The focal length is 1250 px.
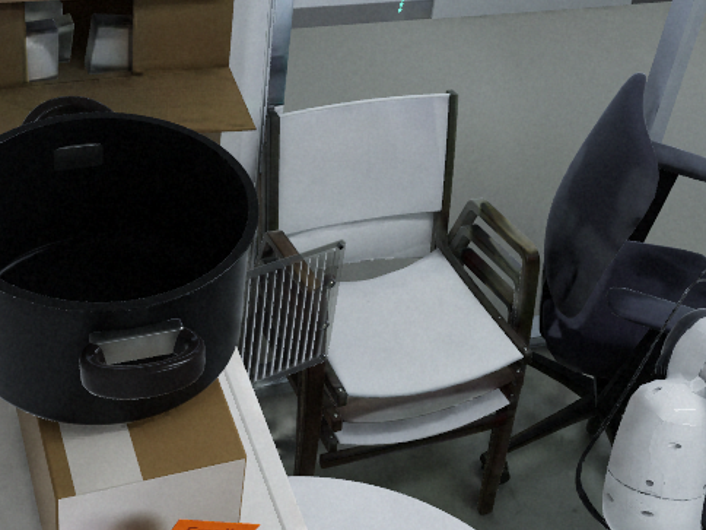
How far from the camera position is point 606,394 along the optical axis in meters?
2.82

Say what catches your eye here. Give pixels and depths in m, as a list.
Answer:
- cardboard box (120, 504): 0.988 m
- black cooking pot (67, 311): 0.918 m
- chair (428, 300): 2.876 m

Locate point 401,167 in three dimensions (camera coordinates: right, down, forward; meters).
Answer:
(0.113, -0.225, 2.885)

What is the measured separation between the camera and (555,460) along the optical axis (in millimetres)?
3277

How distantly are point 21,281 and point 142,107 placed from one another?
0.95 m

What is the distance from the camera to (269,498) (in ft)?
3.83

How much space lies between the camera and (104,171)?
1.12m

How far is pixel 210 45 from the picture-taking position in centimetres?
208.9

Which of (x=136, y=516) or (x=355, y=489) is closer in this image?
(x=136, y=516)

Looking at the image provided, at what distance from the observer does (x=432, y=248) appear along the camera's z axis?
10.020ft

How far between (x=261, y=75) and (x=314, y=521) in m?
0.97

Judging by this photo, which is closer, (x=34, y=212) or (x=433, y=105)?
(x=34, y=212)

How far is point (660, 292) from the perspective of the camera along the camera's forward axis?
3026 millimetres

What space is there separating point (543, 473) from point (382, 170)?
94.1 centimetres

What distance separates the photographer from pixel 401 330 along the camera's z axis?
279.7 cm

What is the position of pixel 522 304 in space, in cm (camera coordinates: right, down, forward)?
(36.7, 8.5, 269.7)

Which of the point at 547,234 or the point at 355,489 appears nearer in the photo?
the point at 355,489

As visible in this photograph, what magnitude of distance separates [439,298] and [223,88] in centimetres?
95.9
